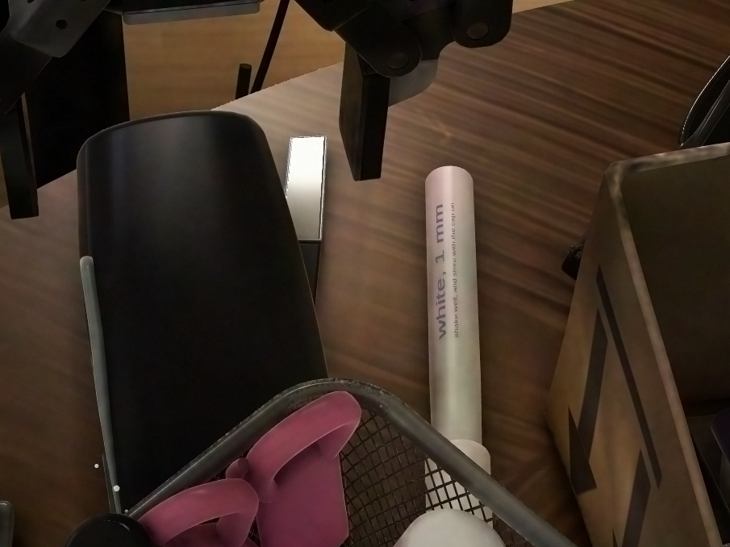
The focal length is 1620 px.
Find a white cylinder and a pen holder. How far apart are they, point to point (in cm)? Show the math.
White cylinder: at (456, 414), depth ≈ 44.0 cm
Pen holder: at (250, 436), depth ≈ 32.1 cm
Difference across the image ≈ 5.1 cm
Depth difference = 44.0 - 32.1 = 11.9 cm
Distance = √(difference across the image² + depth difference²) = √(5.1² + 11.9²) = 12.9 cm
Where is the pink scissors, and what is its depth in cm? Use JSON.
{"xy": [285, 472], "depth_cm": 30.5}
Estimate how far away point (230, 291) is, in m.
0.437
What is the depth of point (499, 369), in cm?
46.9
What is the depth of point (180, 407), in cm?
41.4
